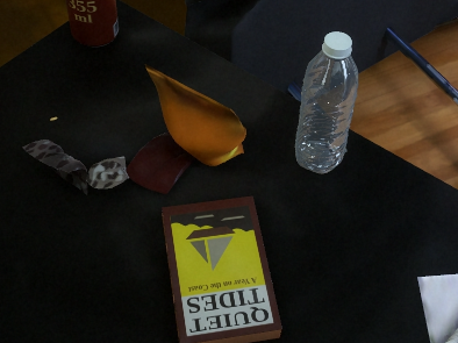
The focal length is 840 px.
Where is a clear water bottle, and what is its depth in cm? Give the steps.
Position in the image: (326, 73)
Endpoints: (301, 97), (354, 106)
Size in pixels = sqrt((354 - 301)**2 + (106 - 97)**2) = 54 px
True size ~ 6.2 cm
Distance from the camera = focal length * true size / size in pixels = 840 * 6.2 / 54 = 96.4 cm
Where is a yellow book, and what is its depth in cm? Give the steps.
Position in the image: (242, 297)
Endpoints: (171, 280), (268, 267)
Size in pixels = sqrt((268 - 171)**2 + (280 - 267)**2) = 98 px
True size ~ 10.7 cm
Distance from the camera = focal length * true size / size in pixels = 840 * 10.7 / 98 = 91.7 cm
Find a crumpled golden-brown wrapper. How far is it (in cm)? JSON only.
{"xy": [199, 127], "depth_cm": 98.0}
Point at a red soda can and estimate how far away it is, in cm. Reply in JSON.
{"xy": [90, 20], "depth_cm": 110.6}
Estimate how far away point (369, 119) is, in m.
1.701
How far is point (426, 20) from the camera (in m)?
1.812
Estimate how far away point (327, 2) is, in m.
1.507
